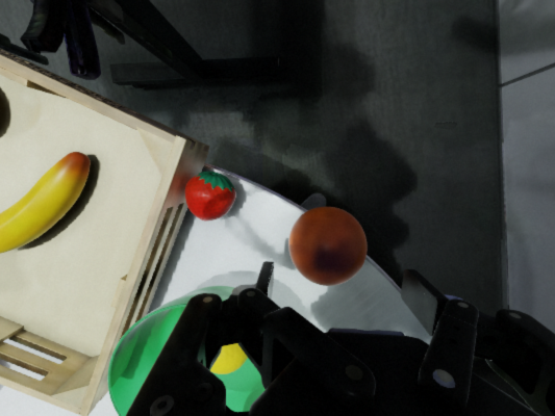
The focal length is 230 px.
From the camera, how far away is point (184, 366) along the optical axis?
0.235 ft

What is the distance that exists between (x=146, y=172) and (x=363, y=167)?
2.792ft

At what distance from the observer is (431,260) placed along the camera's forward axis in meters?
0.98

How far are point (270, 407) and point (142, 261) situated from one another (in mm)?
189

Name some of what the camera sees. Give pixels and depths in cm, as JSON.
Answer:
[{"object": "orange sphere", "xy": [339, 245], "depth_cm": 17.7}, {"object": "small red fruit", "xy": [204, 202], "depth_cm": 20.9}]

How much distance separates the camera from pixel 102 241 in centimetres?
26.8

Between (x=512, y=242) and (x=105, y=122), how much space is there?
132.8cm

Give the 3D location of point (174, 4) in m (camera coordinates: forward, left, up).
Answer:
(0.890, 0.373, 0.752)

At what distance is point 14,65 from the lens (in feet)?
0.63

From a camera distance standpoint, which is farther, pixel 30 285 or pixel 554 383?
pixel 30 285

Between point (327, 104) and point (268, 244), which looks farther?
point (327, 104)

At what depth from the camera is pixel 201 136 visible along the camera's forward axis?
972 millimetres

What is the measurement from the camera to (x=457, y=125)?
866 millimetres

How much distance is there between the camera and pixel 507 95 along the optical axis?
0.80 meters

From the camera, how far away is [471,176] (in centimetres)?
89.6

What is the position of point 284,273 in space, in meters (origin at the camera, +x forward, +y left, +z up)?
(0.260, -0.010, -0.073)

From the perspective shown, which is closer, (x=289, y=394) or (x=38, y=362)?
(x=289, y=394)
